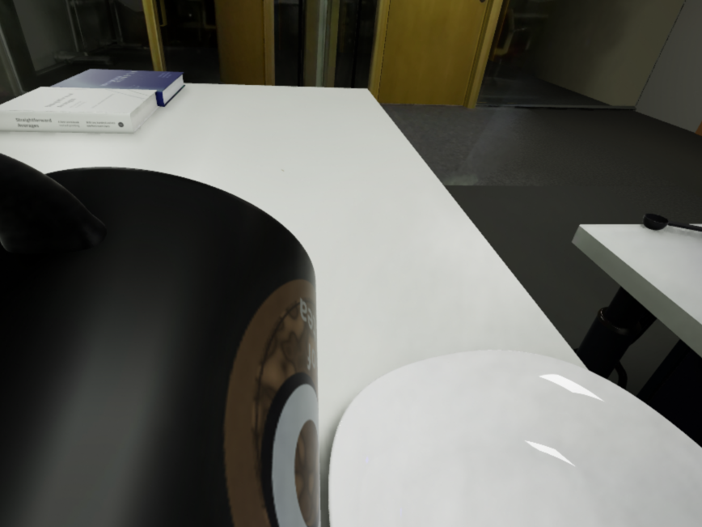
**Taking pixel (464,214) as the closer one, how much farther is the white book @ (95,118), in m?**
0.112 metres

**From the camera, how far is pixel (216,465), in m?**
0.057 metres

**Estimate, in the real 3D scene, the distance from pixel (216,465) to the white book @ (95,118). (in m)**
0.770 metres

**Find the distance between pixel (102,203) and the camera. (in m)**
0.068 metres

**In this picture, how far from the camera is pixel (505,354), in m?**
0.279 metres

